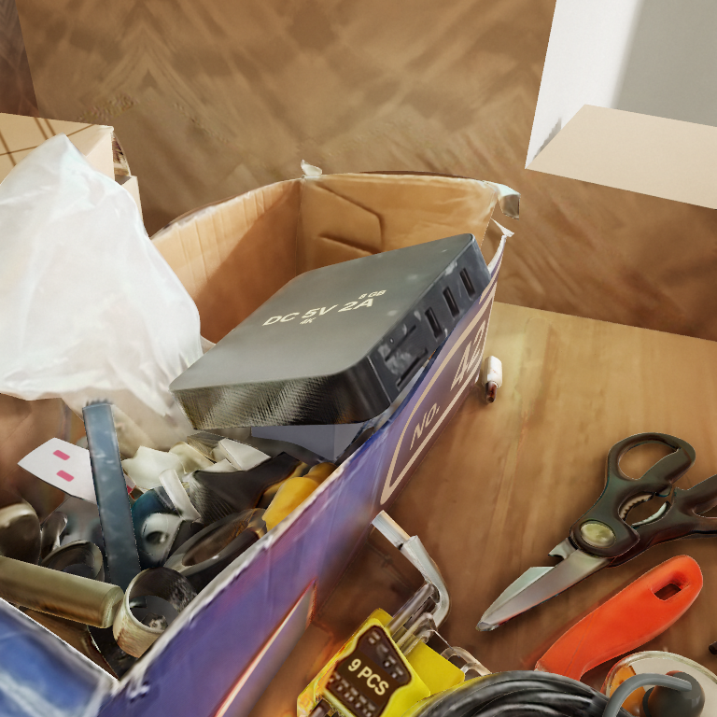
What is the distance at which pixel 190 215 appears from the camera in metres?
0.385

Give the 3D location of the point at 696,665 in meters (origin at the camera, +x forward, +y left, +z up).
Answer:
(0.284, -0.135, -0.123)

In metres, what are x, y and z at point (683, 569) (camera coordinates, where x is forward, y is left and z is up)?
(0.333, -0.152, -0.099)

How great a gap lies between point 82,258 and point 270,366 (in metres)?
0.086

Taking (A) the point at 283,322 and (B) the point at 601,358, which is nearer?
(A) the point at 283,322

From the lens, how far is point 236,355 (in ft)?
1.048

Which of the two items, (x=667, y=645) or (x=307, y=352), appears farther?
(x=667, y=645)

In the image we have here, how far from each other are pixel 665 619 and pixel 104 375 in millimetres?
272

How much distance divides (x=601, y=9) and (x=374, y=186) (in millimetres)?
903

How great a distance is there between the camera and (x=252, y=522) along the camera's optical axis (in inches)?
10.24

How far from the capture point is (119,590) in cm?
23.7

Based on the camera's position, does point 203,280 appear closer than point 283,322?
No

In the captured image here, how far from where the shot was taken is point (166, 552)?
0.287 m

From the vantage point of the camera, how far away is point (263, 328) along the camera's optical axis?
13.30 inches

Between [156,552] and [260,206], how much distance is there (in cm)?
22.7

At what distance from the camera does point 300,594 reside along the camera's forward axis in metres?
0.270

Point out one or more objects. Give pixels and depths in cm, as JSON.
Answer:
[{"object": "blue hacksaw blade", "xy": [103, 447], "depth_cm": 31.0}, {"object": "grey cable", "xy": [637, 680], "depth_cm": 24.0}, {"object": "orange knife", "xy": [631, 624], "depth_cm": 30.7}, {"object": "black media box", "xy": [294, 365], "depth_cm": 27.6}, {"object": "black scissors", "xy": [602, 540], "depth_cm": 33.8}]

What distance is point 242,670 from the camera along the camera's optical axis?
248 mm
